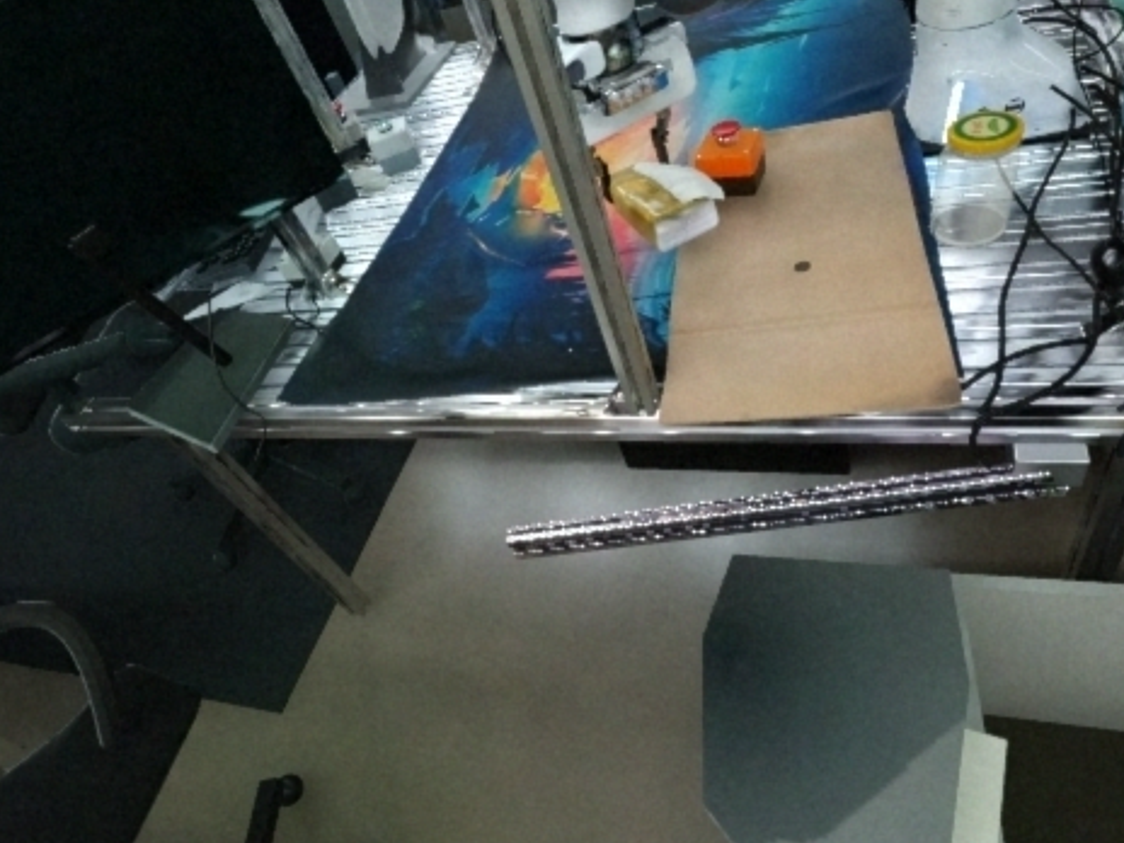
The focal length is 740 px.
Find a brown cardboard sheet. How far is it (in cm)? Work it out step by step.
Location: (858, 279)
Endpoints: (676, 275), (927, 259)
Span in the image = √((927 - 676)² + (275 - 259)²) = 252 px
Actual span ≈ 28.6 cm
Depth = focal length · actual span / span in the image = 740 · 28.6 / 252 = 84.0 cm
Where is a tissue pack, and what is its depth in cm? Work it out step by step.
Location: (667, 224)
Endpoints: (624, 220), (709, 177)
Span in the image = √((709 - 624)² + (220 - 177)²) = 95 px
Actual span ≈ 11.6 cm
Depth = focal length · actual span / span in the image = 740 · 11.6 / 95 = 90.4 cm
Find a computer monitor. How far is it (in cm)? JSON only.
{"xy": [170, 83], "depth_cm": 84.3}
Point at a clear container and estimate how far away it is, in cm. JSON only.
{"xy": [972, 219], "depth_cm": 81.2}
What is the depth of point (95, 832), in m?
0.855
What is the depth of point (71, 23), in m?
0.776
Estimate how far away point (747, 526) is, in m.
0.777
